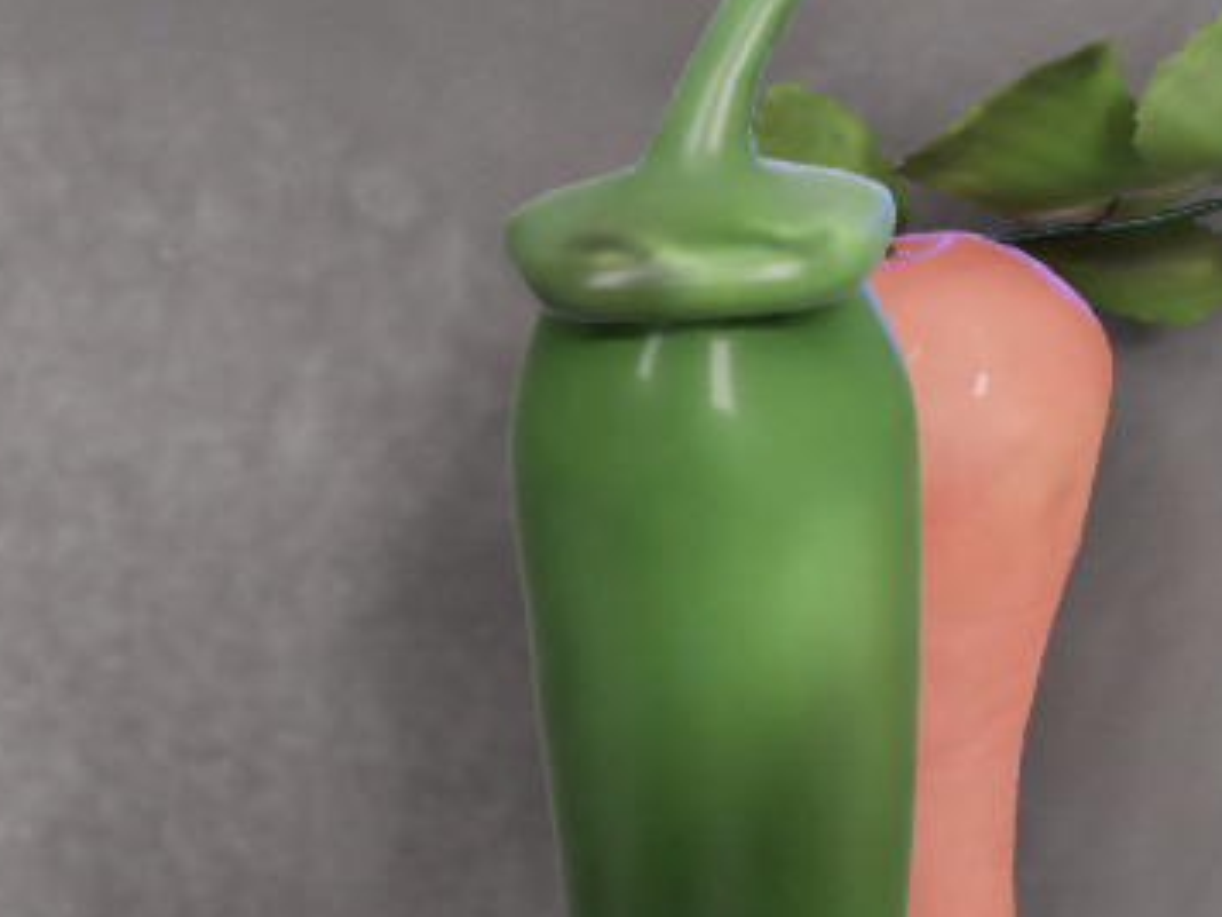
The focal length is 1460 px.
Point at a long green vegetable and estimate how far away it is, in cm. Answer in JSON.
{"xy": [681, 475], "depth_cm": 8.9}
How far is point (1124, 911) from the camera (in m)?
0.195
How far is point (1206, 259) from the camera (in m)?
0.166
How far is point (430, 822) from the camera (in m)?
0.198
